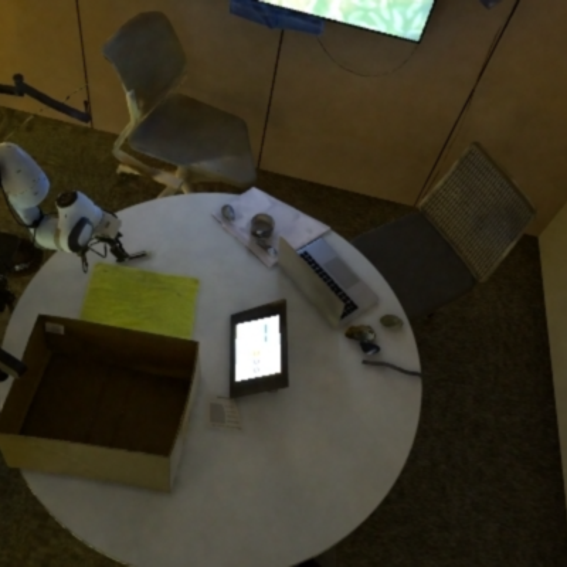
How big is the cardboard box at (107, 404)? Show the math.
True span ≈ 48.3 cm
Opposite edges: (9, 387), (189, 419)
Apparent span = √((189 − 9)² + (419 − 387)²) = 183 px
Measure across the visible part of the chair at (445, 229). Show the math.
True span ≈ 46.8 cm
Opposite edges: (422, 201), (486, 280)
Apparent span = √((486 − 422)² + (280 − 201)²) = 102 px
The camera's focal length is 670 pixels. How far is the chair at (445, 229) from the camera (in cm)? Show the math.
Distance = focal length × true span / apparent span = 670 × 46.8 / 102 = 307.4 cm
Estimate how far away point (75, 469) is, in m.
1.878
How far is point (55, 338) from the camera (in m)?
1.950
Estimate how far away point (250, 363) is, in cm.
215.0
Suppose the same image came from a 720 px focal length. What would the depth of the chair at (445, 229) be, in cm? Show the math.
Distance = focal length × true span / apparent span = 720 × 46.8 / 102 = 330.4 cm
